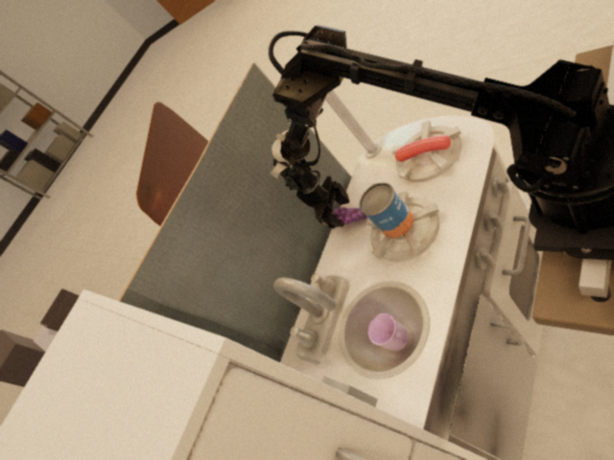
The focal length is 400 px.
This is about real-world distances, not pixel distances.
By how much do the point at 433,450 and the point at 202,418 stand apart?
0.37 m

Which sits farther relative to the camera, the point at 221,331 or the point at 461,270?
the point at 221,331

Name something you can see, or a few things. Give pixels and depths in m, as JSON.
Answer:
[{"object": "can", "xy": [391, 208], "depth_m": 0.647}, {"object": "spout", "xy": [282, 287], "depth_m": 0.604}, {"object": "tap handle", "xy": [297, 333], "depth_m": 0.671}, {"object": "red sausage", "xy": [416, 147], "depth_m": 0.754}, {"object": "cupboard door", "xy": [501, 384], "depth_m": 0.717}, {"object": "purple cup", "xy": [379, 329], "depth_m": 0.685}]

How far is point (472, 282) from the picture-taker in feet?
2.14

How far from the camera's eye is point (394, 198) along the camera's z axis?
648mm

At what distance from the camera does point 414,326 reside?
0.67 meters

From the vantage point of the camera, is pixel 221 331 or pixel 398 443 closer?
pixel 398 443

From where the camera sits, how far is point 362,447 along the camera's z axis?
40.9 centimetres

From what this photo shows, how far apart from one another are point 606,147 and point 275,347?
25.41 inches

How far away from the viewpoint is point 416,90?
381mm

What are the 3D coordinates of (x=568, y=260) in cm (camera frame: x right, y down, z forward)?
(28.4, 3.3, 43.7)

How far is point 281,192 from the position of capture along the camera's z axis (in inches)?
31.80

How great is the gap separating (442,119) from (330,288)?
41.2 centimetres

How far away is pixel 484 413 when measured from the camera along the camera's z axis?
66.0 centimetres

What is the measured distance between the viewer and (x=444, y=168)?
73.0 cm

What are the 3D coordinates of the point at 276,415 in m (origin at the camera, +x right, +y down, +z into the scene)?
(-0.024, 0.150, 0.325)

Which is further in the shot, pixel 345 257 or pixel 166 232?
pixel 345 257

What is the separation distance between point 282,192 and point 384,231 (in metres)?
0.23
